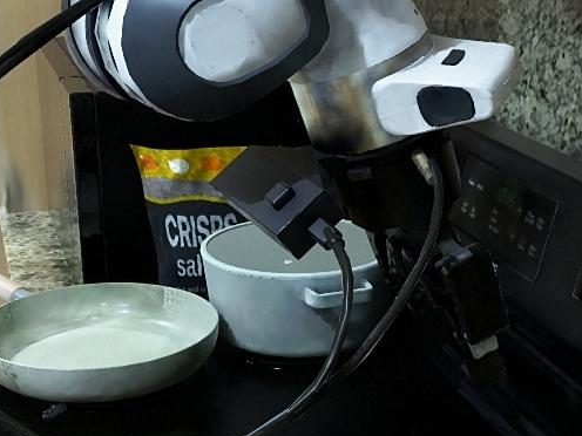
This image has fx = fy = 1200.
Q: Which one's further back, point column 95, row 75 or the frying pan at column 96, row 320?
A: The frying pan at column 96, row 320
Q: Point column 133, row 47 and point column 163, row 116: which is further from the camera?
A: Point column 163, row 116
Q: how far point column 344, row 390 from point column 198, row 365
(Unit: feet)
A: 0.6 ft
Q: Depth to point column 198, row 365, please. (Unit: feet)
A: 4.5 ft
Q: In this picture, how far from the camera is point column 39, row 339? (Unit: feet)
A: 5.0 ft
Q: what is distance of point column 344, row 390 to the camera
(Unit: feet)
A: 4.6 ft
